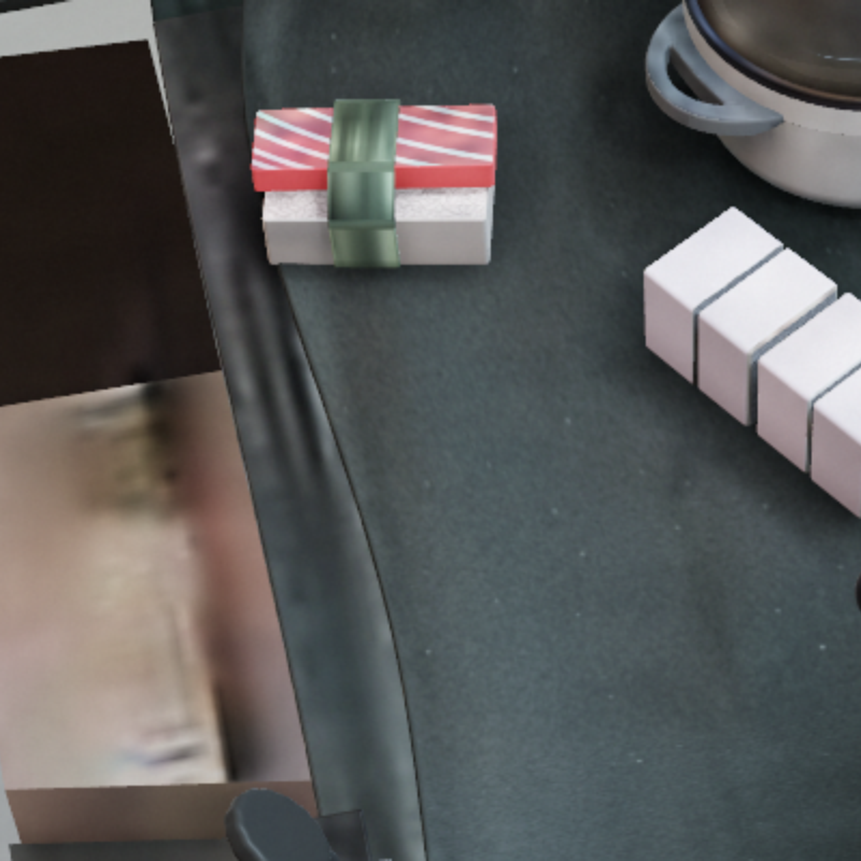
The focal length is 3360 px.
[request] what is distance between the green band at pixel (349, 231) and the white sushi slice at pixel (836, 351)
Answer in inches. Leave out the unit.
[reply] 6.3
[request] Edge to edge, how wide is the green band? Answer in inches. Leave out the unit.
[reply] 0.8
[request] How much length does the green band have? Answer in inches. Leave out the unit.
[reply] 2.1
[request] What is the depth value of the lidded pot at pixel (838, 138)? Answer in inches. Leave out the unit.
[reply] 39.6
